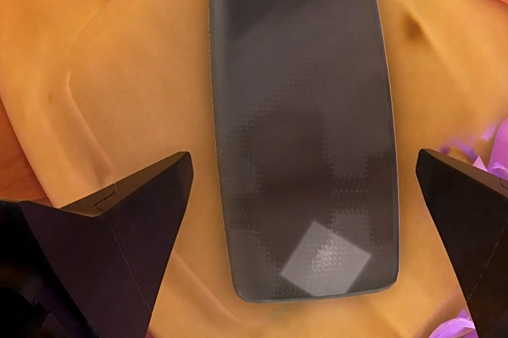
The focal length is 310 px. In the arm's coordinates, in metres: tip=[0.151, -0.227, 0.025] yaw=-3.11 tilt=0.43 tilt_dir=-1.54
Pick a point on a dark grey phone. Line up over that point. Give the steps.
Dark grey phone: pixel (308, 196)
Where the gripper would land: (305, 162)
Error right in the image ≈ 0.002 m
Error up in the image ≈ -0.014 m
Image right, in the arm's axes = (cos(yaw), sin(yaw)) = (cos(-3.11), sin(-3.11)) = (-1.000, -0.032)
Image up, in the arm's axes = (-sin(yaw), cos(yaw)) = (0.032, -1.000)
Move = error right × image right + error up × image up = 0.002 × (-1.000, -0.032) + (-0.014) × (0.032, -1.000) = (-0.002, 0.014) m
Target = tip + move = (0.151, -0.227) + (-0.002, 0.014) = (0.149, -0.213) m
Length of the move = √((-0.002)² + 0.014²) = 0.014 m
Lined up already (within 0.02 m)? 0.014 < 0.02, so yes
